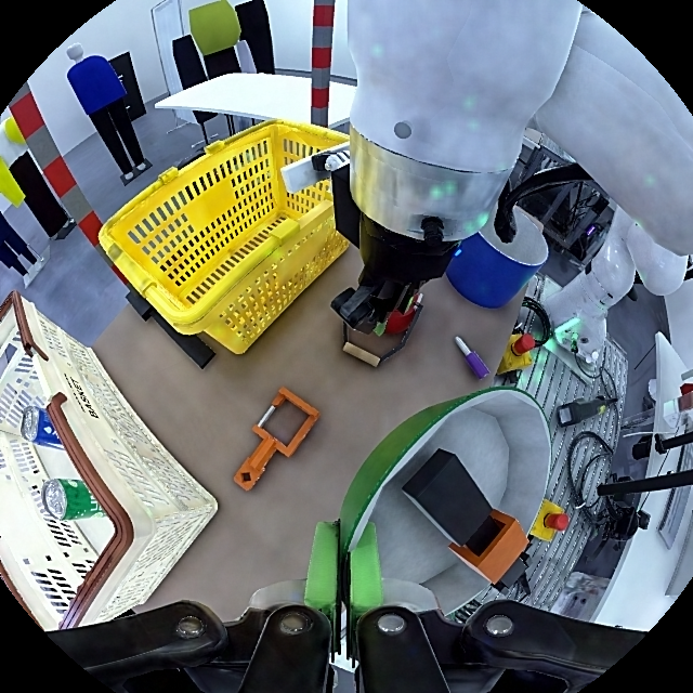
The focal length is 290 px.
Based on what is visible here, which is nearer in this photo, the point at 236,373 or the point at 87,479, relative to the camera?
the point at 87,479

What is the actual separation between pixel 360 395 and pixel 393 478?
0.309m

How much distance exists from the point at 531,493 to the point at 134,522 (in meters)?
0.253

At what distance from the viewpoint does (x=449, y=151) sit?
0.286 feet

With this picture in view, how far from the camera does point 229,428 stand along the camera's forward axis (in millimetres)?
362

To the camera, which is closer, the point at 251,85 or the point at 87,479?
the point at 87,479

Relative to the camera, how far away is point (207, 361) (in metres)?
0.391

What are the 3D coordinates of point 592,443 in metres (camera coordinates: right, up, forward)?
(0.613, -0.241, 0.499)

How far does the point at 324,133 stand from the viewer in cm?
35.6

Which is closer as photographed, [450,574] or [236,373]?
[450,574]

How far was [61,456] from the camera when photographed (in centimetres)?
29.3

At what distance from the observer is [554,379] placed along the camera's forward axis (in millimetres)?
562

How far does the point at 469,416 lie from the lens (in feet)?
0.329

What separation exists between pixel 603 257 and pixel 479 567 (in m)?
0.655

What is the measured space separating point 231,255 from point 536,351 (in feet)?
2.308

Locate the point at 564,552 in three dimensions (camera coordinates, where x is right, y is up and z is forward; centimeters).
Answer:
(49.1, -46.4, 39.0)

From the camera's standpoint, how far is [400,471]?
0.290ft
